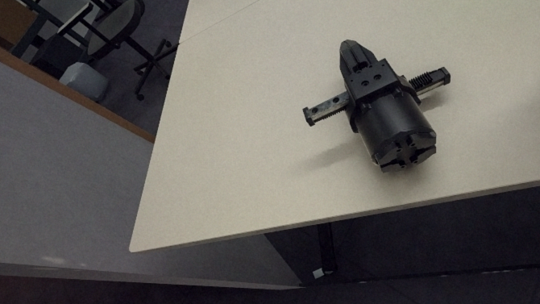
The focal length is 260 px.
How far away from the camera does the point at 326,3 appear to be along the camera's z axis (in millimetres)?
369

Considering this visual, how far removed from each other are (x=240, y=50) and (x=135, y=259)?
388mm

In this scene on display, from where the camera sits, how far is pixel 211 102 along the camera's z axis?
40.0 centimetres

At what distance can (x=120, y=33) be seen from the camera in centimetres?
178.4

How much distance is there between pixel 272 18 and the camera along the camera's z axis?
0.42 m

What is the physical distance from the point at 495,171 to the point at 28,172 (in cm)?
62.6

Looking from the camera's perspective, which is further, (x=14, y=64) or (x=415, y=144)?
(x=14, y=64)

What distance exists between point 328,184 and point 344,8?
0.25m

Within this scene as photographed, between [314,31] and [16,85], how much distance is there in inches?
29.68

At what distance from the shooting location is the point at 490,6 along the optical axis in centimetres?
24.2

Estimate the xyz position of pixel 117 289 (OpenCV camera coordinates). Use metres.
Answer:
(-0.785, 0.711, 1.426)

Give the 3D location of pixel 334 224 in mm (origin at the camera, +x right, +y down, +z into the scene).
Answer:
(247, 277, 1002)

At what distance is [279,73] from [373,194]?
0.21 m

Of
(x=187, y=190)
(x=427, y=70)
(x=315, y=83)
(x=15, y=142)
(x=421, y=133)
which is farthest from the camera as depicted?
(x=15, y=142)

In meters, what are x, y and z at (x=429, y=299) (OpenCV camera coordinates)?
(0.473, 0.437, 0.766)

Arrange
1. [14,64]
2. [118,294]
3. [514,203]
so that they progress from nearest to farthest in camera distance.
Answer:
[514,203] → [14,64] → [118,294]

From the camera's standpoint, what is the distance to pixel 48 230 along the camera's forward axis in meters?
0.39

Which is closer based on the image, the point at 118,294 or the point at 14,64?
the point at 14,64

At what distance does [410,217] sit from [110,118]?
1.33m

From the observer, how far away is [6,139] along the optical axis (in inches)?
19.09

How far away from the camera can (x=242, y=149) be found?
324 mm

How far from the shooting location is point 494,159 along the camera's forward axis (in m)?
0.19

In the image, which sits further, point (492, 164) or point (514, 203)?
point (514, 203)
